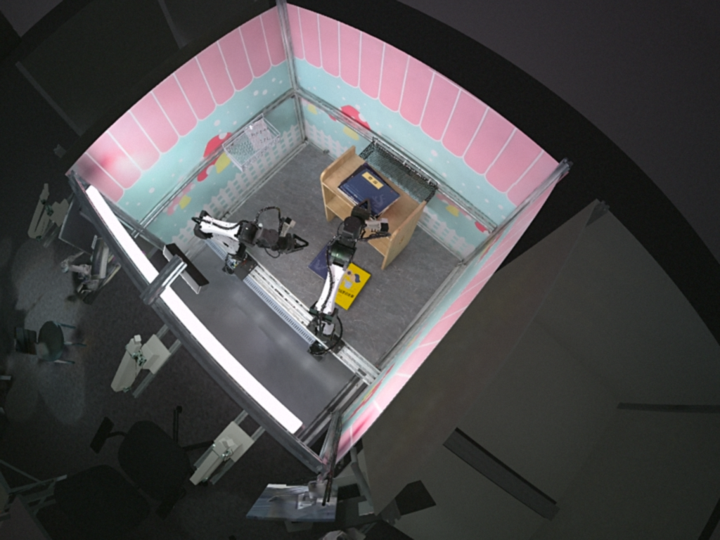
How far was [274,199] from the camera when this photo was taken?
73.26 inches

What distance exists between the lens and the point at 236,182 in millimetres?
1797

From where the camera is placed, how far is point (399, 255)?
1791 mm

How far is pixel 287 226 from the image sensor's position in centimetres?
142.6

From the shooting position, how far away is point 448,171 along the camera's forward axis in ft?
4.459

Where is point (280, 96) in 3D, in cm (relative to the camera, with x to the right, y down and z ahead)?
(-39.8, -86.5, 155.7)

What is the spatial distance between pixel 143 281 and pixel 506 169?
3.871 ft

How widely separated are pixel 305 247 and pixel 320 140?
660 mm

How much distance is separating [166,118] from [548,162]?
1.368 m

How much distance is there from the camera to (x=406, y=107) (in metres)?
1.230

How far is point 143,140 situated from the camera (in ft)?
3.580

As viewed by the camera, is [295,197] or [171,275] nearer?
[171,275]

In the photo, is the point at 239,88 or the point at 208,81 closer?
the point at 208,81

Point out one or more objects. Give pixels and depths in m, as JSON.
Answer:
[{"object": "white wire basket", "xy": [233, 160], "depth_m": 1.545}, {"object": "blue book", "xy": [367, 180], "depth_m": 1.342}, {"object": "black wire basket", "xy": [434, 190], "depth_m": 1.420}]

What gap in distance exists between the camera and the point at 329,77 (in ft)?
4.522

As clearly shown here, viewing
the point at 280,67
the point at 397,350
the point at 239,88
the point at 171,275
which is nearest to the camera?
the point at 171,275

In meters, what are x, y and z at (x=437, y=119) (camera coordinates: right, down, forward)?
(0.283, -0.549, 1.162)

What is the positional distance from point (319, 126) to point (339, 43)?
67.1cm
